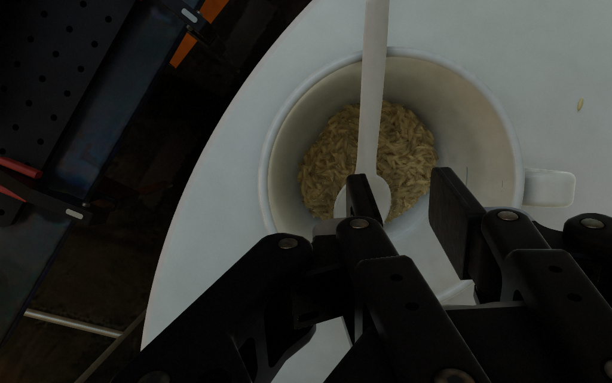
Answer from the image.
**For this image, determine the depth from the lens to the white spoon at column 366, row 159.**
24.2 centimetres

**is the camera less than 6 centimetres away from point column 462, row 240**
No

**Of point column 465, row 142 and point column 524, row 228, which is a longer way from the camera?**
Point column 465, row 142

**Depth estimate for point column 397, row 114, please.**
28.1 centimetres

